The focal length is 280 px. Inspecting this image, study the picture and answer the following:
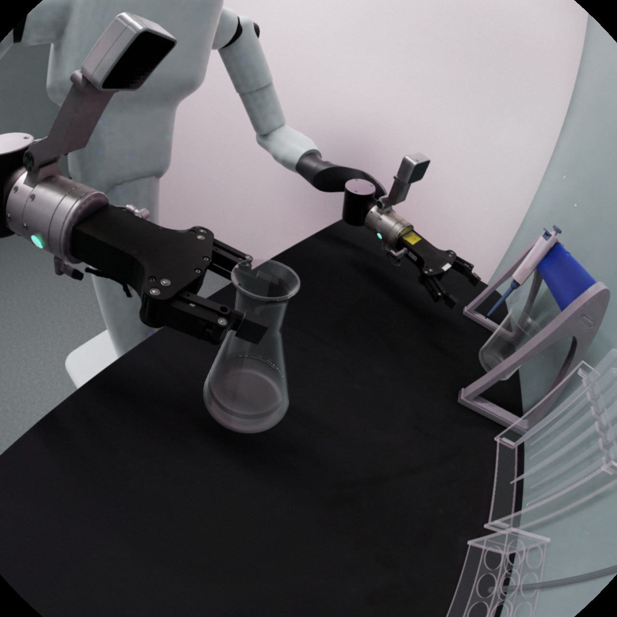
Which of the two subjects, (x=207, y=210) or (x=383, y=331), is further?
(x=207, y=210)

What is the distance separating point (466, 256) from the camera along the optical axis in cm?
103.1

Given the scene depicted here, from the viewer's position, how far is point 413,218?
1075 millimetres

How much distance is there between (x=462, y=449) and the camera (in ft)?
1.056

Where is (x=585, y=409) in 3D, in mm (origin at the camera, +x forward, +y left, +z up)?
(239, -392, -144)

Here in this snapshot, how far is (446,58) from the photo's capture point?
67.3cm

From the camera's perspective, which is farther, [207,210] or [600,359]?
[207,210]

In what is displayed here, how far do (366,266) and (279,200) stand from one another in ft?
2.867

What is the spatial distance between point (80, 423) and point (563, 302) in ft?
2.077

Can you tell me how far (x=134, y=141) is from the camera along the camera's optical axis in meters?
0.326

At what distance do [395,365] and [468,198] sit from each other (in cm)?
87.3

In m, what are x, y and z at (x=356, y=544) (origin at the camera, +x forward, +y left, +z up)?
(0.211, -0.049, -0.240)

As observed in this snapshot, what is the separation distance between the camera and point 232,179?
1417mm

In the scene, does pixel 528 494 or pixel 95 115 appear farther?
pixel 528 494

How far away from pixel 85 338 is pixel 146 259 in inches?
54.18

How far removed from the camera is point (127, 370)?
299 mm

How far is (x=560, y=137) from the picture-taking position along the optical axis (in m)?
0.584

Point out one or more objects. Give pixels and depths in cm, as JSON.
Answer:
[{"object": "translucent tube", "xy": [576, 477], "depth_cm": 15.3}, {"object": "erlenmeyer flask", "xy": [250, 401], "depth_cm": 21.4}, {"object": "low test tube rack", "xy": [486, 569], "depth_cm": 16.2}]
